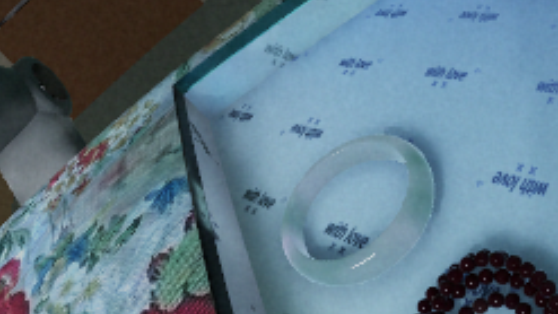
(1) Any idea how wide the pale jade bangle at (x=398, y=245) is? Round it. Tell me briefly.
Solution: The true width of the pale jade bangle at (x=398, y=245) is 0.07 m.
(2) What's the depth to the pale jade bangle at (x=398, y=245)? Round it. Tell me briefly.
Solution: The distance from the camera to the pale jade bangle at (x=398, y=245) is 0.18 m.
